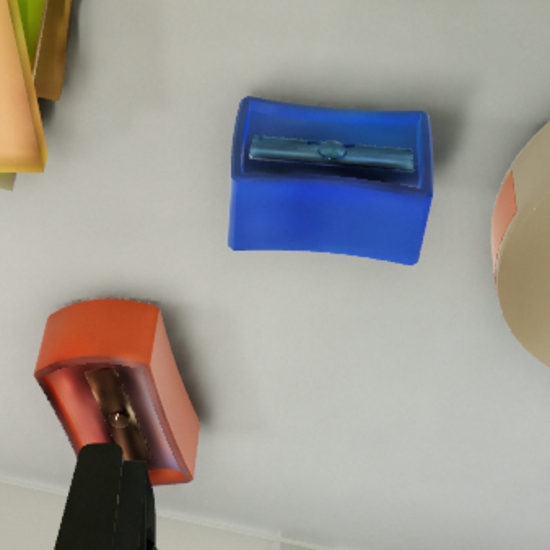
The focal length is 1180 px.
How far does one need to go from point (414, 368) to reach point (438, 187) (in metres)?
0.038

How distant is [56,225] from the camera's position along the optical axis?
180 millimetres

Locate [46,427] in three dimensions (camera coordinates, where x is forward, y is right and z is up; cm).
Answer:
(21.4, -4.2, -2.8)

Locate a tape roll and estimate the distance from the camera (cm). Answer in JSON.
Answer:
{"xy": [532, 241], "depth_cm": 16.0}

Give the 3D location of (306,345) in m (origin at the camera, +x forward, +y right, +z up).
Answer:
(0.195, 0.005, -0.012)

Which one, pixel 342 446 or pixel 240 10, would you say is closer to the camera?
pixel 240 10

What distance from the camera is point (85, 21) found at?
0.510ft

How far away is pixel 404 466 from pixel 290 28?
93 mm

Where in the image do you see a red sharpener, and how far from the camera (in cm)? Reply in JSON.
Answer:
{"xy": [124, 389], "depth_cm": 18.8}

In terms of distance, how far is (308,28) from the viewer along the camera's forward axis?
15.5 cm

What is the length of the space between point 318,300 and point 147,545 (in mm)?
96

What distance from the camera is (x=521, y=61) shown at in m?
0.156

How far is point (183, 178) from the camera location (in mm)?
172

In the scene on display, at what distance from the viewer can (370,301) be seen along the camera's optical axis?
0.187 m

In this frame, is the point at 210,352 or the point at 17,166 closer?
the point at 17,166

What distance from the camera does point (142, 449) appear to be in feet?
0.650

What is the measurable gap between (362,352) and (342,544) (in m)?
0.057

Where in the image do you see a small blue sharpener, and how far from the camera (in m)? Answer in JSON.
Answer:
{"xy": [332, 186], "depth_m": 0.150}

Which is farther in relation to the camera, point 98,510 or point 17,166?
point 17,166

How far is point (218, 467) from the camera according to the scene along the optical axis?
219 millimetres
